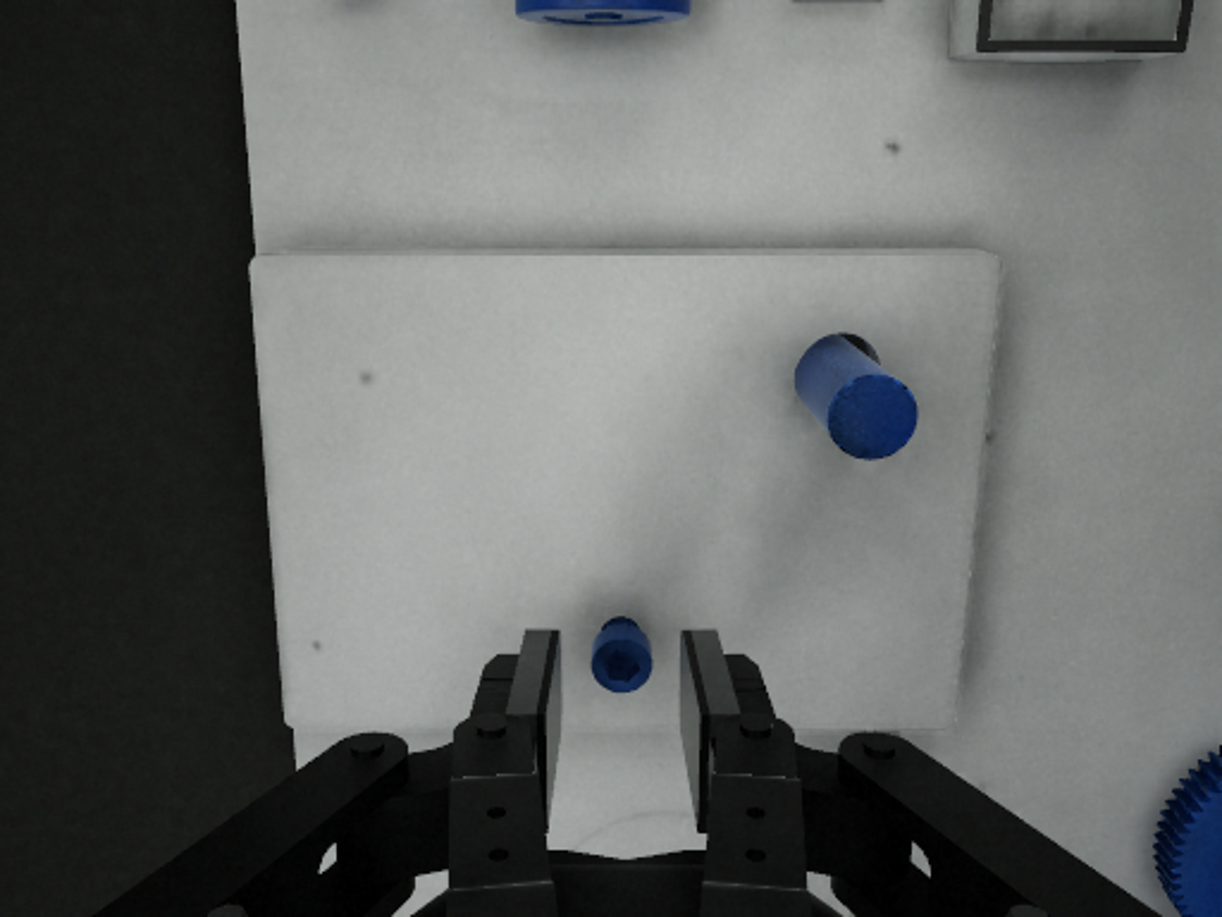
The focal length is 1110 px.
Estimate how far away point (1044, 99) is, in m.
0.227
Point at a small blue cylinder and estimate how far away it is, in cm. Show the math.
Location: (619, 669)
Edge pixels: (591, 654), (651, 654)
Size in pixels = 651 − 591 = 60 px
Actual size ≈ 1.2 cm
Depth = focal length × actual size / size in pixels = 1110 × 1.2 / 60 = 22.2 cm
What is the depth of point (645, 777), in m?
0.271
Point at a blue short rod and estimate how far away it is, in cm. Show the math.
Location: (855, 419)
Edge pixels: (823, 429), (882, 370)
Size in pixels = √((882 − 823)² + (429 − 370)²) = 83 px
Actual size ≈ 1.4 cm
Depth = focal length × actual size / size in pixels = 1110 × 1.4 / 83 = 18.7 cm
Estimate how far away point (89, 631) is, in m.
0.268
